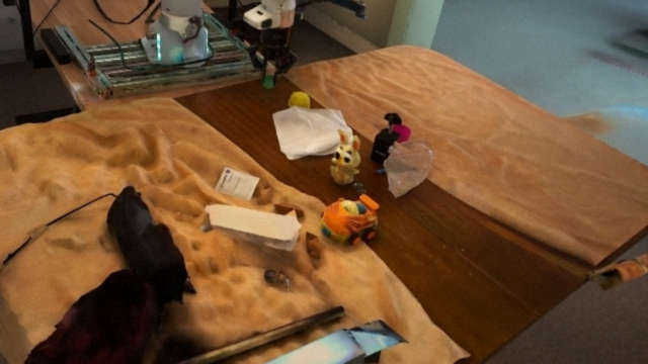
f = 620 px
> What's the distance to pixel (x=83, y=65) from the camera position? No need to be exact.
approx. 1.7 m
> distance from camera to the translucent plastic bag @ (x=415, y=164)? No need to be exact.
approx. 1.5 m
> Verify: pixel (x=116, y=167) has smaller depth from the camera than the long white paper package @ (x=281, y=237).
nope
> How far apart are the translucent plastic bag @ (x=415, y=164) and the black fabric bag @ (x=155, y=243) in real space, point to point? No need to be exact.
approx. 0.7 m
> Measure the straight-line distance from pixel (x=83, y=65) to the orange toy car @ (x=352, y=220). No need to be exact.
approx. 0.9 m
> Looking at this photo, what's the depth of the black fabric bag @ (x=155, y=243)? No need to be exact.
approx. 1.1 m
